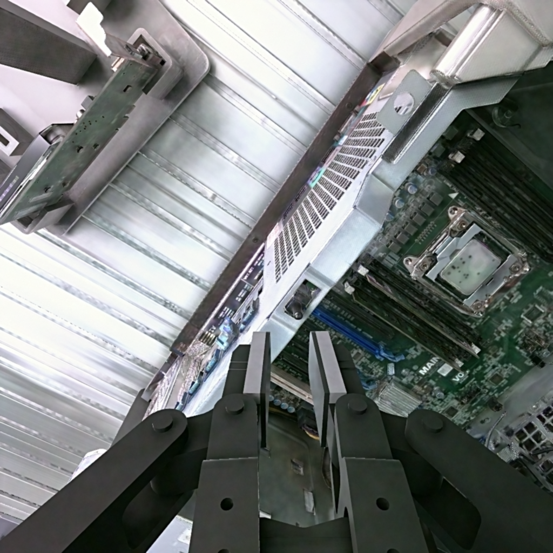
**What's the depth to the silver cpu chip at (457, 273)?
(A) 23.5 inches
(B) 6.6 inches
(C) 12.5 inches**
(C) 12.5 inches

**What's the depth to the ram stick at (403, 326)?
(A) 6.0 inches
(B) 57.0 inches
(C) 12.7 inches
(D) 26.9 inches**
(C) 12.7 inches

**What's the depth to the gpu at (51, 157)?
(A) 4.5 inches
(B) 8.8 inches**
(B) 8.8 inches

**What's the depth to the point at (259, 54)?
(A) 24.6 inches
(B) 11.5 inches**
(B) 11.5 inches

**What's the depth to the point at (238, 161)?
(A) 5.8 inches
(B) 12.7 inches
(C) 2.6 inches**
(B) 12.7 inches

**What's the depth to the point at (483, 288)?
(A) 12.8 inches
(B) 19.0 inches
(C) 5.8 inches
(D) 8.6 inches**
(A) 12.8 inches

